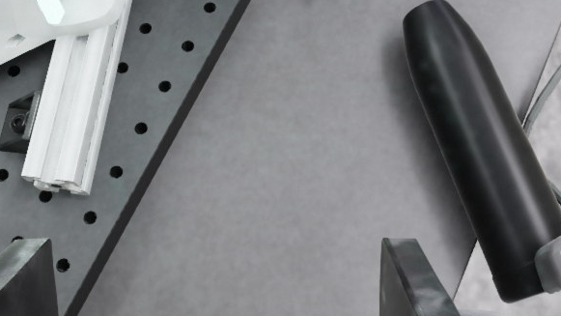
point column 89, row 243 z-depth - 31.1cm
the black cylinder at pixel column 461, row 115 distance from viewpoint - 30.4cm
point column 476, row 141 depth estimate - 29.9cm
